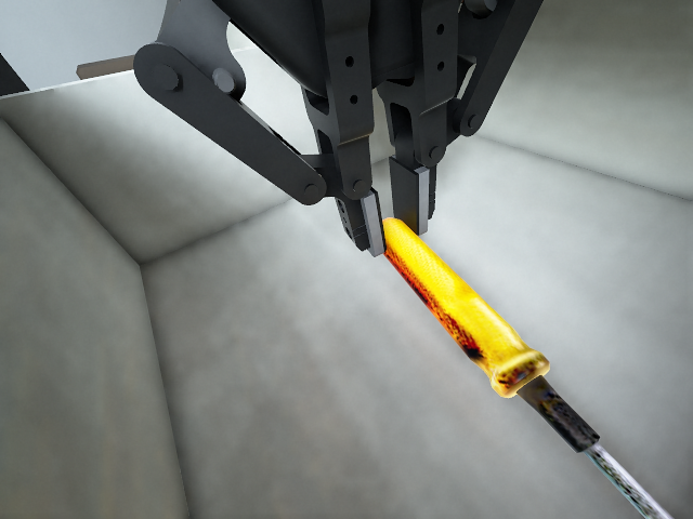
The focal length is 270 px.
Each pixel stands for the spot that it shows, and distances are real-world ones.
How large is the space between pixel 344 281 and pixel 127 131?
163mm

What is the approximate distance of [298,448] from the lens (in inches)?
4.67

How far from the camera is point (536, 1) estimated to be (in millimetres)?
88

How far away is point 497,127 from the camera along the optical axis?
29.8cm

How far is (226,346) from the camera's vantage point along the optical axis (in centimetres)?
15.7

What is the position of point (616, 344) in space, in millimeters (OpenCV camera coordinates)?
(136, 43, 137)

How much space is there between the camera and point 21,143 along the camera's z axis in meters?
0.141

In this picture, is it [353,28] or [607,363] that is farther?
[607,363]

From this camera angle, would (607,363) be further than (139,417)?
Yes

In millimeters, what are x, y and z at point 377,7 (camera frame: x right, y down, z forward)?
(8, -67, 72)

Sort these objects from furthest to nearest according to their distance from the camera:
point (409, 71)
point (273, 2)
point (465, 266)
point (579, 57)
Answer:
point (579, 57)
point (465, 266)
point (409, 71)
point (273, 2)

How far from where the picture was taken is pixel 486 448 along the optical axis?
0.370 ft

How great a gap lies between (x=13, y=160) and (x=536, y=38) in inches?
14.48

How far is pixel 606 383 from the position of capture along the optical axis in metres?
0.125

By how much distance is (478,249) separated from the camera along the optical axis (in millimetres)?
192

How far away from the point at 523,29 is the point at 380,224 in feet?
0.270

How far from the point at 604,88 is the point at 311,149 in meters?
0.242

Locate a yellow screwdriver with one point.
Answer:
(479, 327)
